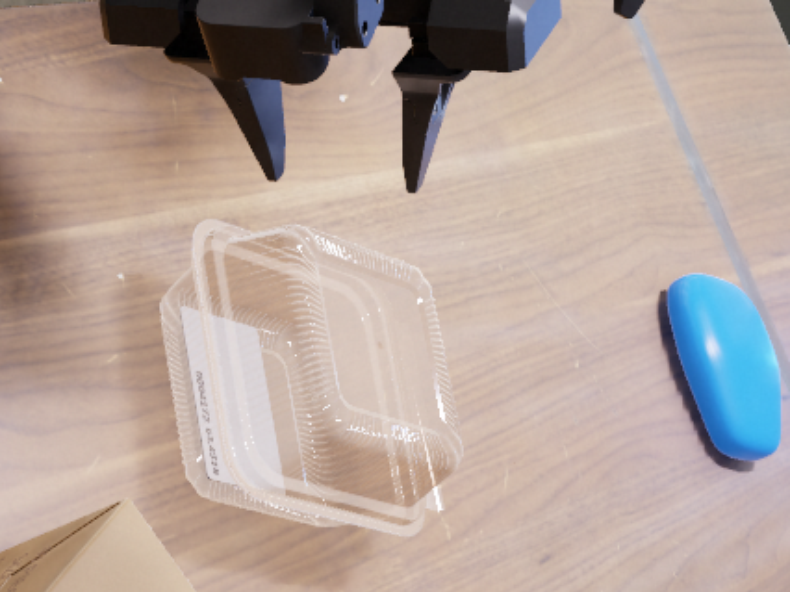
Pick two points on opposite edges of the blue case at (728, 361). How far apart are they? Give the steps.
Physical size ≈ 11.6 cm
Edges: (699, 273), (761, 458)
Apparent size = √((761 - 699)² + (458 - 273)²) = 195 px
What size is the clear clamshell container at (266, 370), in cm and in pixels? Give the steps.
Physical size ≈ 13.0 cm
Edges: (295, 521), (328, 234)
Apparent size = √((328 - 295)² + (521 - 234)²) = 289 px
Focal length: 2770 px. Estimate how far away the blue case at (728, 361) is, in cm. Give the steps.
Depth = focal length · physical size / apparent size = 2770 · 11.6 / 195 = 164.8 cm
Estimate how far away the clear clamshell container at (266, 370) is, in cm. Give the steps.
Depth = focal length · physical size / apparent size = 2770 · 13.0 / 289 = 124.6 cm
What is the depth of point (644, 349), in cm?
162.5
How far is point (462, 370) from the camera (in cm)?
146.3
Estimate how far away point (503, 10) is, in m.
1.099
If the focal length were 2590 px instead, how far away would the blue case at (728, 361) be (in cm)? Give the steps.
Depth = focal length · physical size / apparent size = 2590 · 11.6 / 195 = 154.1 cm
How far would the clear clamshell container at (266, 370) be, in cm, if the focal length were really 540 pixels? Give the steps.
Depth = focal length · physical size / apparent size = 540 · 13.0 / 289 = 24.3 cm
